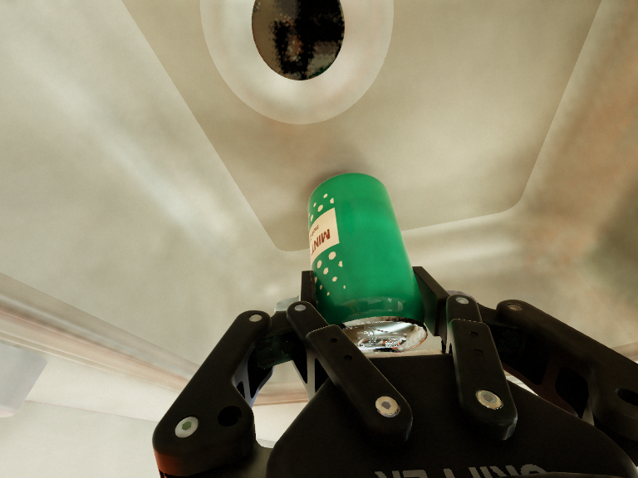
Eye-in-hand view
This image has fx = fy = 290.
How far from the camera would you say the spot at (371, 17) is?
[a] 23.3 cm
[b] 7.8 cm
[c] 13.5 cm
c

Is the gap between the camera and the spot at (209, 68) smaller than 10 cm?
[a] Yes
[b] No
b

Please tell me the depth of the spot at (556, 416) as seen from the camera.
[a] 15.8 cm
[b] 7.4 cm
b

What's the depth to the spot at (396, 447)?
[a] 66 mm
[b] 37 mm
a

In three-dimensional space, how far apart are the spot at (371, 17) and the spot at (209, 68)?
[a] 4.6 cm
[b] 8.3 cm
b

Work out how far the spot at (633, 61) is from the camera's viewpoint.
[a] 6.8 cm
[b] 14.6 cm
b

